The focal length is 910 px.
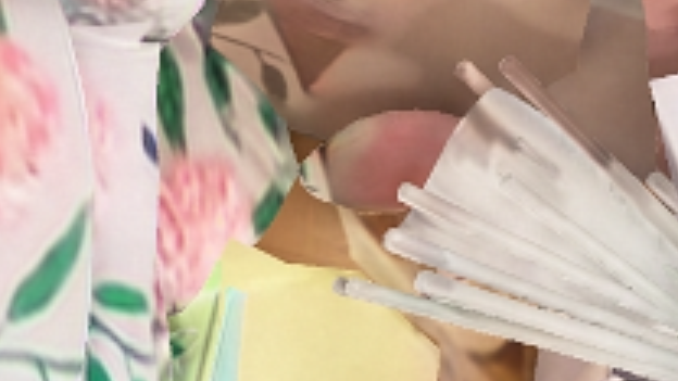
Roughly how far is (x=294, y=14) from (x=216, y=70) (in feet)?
0.218

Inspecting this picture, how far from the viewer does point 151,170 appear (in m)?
0.460

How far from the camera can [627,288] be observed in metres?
0.409

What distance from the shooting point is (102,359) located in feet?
1.410

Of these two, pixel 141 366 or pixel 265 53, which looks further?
pixel 265 53

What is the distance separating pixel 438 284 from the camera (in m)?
0.357

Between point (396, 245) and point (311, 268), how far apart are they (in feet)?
0.511

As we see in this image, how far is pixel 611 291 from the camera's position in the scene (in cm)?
40.2

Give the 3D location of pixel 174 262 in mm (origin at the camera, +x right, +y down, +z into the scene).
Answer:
(-88, 38, 478)

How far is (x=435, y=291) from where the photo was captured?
0.357m

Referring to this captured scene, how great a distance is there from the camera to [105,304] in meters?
0.438

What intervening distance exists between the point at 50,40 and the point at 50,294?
0.395 feet

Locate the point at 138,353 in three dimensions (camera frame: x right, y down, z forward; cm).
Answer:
(-9.9, 8.0, 43.8)

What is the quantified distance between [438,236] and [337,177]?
105 millimetres

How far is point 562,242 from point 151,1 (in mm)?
219

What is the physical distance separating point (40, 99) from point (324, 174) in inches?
5.91

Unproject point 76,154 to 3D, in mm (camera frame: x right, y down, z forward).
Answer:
(-125, -17, 425)

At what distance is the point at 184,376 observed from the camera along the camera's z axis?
0.468m

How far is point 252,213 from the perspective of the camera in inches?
20.01
